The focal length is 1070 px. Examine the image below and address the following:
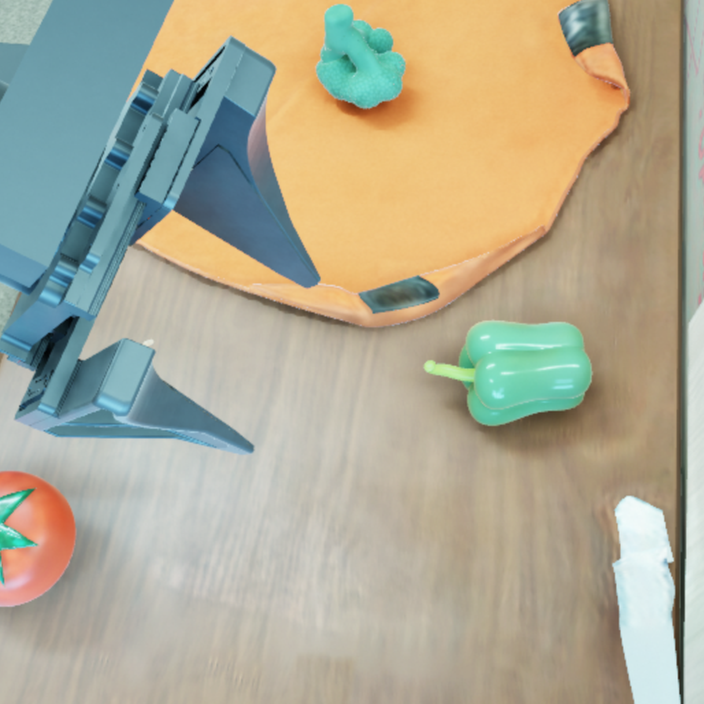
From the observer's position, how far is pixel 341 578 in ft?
1.583

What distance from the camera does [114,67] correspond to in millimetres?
261

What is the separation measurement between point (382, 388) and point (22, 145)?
30.4 centimetres

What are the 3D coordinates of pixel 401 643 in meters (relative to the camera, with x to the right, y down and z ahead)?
(0.022, 0.127, 0.466)

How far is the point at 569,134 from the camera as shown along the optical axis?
60.5 cm

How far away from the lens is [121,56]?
0.861 ft

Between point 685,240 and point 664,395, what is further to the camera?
point 685,240

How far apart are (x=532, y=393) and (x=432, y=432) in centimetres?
5.5

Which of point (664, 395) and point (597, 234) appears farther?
point (597, 234)

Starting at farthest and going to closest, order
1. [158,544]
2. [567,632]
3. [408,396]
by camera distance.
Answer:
[408,396] > [158,544] > [567,632]

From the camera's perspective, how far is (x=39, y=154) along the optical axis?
25.0 cm

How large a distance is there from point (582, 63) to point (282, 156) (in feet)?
0.605

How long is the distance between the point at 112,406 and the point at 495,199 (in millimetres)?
335

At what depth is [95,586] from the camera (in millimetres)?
488

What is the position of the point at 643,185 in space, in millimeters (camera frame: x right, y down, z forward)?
(159, -91, 586)

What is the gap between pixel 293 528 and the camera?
49.6cm

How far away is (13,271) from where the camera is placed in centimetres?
26.2
